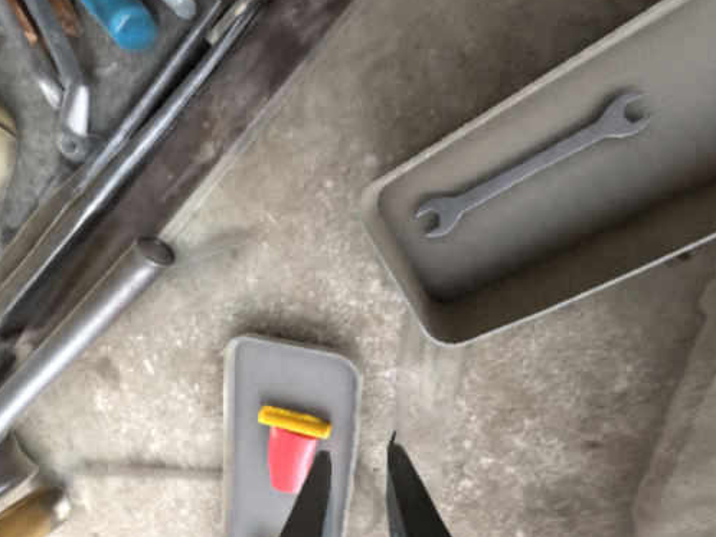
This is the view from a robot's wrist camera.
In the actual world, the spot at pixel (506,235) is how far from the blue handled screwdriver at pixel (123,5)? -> 22.8 centimetres
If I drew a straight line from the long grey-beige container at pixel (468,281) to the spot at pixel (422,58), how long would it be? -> 11.3 centimetres
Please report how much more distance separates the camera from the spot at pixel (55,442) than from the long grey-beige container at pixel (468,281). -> 10.2 centimetres
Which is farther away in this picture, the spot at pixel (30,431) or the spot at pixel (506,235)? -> the spot at pixel (30,431)
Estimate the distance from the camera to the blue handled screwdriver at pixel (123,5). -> 16.6 centimetres
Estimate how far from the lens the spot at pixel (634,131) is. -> 12.7 centimetres
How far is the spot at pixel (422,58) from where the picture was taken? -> 15.5 centimetres
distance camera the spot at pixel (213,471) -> 22.7 centimetres
